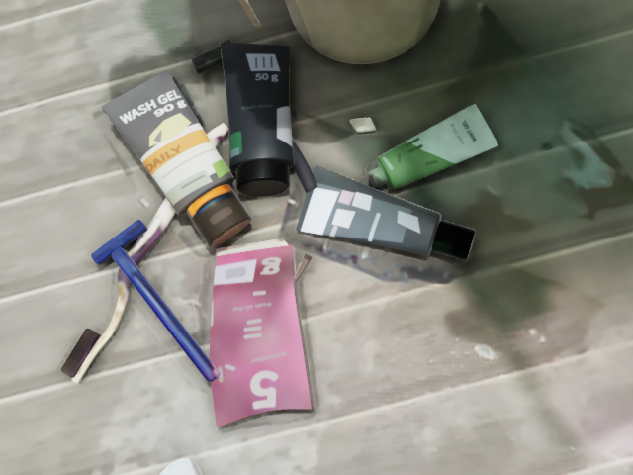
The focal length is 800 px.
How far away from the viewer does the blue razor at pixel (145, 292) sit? The depth is 497 mm.
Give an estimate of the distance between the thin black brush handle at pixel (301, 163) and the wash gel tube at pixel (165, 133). Best guess: 88 mm.
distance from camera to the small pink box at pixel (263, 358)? Close to 484 mm.
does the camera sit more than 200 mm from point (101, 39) Yes
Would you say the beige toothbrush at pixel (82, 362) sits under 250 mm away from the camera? No
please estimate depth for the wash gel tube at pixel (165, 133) The camera is 500 mm from the wash gel tube at pixel (165, 133).
